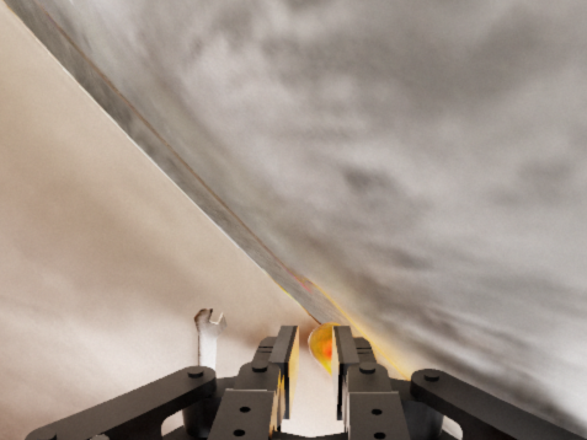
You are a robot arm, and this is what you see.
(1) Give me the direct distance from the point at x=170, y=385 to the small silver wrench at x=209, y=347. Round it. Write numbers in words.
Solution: five centimetres
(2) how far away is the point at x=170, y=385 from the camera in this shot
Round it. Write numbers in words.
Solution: ten centimetres
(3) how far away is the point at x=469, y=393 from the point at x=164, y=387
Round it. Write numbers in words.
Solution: eight centimetres
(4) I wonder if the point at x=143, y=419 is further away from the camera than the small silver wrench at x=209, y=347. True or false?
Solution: false
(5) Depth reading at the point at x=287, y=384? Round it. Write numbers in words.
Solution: twelve centimetres
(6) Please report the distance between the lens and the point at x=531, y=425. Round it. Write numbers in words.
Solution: seven centimetres
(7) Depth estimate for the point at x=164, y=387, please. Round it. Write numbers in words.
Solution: nine centimetres
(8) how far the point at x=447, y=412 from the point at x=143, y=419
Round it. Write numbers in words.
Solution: eight centimetres
